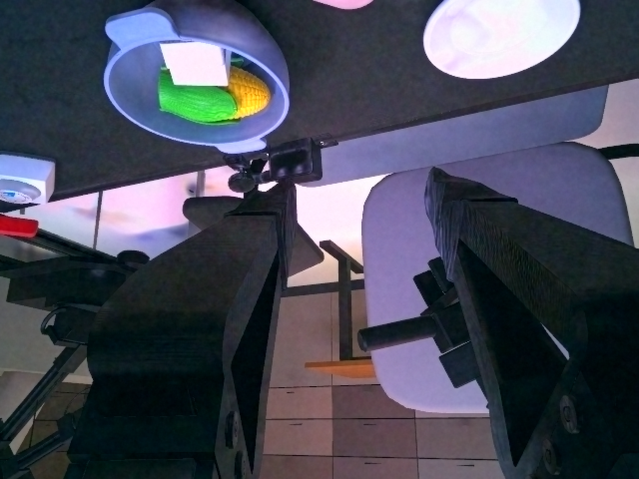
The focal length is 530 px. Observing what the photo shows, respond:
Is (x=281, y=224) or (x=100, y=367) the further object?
(x=281, y=224)

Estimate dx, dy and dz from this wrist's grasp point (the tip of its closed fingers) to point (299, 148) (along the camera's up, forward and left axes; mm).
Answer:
(73, 361, 31)

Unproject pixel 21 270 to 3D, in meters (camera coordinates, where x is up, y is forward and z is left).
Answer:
(-0.050, 0.841, 0.476)

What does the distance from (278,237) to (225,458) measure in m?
0.057

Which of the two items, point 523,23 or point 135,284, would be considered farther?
point 523,23

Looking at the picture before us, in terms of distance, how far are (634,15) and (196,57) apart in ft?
0.961

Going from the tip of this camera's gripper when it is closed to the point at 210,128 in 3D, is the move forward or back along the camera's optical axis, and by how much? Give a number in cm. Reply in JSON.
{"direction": "forward", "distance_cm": 26.4}

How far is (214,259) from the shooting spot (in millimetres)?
93

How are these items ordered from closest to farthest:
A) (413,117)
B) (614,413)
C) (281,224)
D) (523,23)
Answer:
(614,413) < (281,224) < (523,23) < (413,117)

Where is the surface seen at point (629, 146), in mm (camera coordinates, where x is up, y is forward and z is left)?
(205, 1154, -680)

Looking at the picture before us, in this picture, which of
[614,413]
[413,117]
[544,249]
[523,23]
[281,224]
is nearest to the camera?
[614,413]

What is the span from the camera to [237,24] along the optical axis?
1.022 ft

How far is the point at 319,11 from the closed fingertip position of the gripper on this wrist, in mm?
246

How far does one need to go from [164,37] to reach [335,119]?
206 millimetres

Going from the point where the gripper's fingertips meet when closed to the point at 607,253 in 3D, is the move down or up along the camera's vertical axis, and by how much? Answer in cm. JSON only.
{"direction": "down", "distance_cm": 1.8}

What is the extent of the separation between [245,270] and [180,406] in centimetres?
2.5

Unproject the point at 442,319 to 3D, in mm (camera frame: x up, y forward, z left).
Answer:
(-83, 542, -127)

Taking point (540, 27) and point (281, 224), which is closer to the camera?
point (281, 224)

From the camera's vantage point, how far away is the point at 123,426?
0.070 meters

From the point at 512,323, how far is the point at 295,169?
1.329ft

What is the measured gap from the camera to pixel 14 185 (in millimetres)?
533

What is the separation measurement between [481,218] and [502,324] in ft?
0.082

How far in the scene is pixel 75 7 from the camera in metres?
0.347

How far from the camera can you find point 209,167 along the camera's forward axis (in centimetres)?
55.8

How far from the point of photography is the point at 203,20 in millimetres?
302

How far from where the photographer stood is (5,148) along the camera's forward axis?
1.714 ft

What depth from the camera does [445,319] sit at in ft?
1.779
